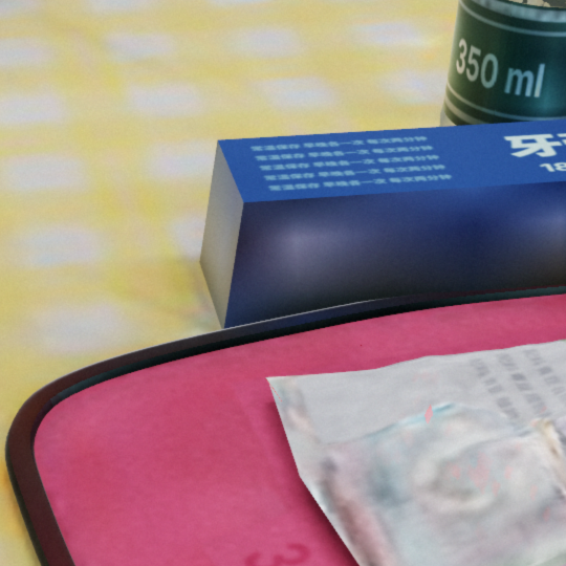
What's the depth of the dark blue long box near (329,189) in this frame? [cm] Answer in a sentence. -> It's 55.9 centimeters away.
How far does the dark blue long box near (329,189) sit from the point at (145,83)? [cm] Tell me briefly. -> About 18.8 centimeters, straight-line.
please estimate depth for the point at (156,202)
[cm] Answer in a sentence. -> The camera is 63.7 centimeters from the point at (156,202).
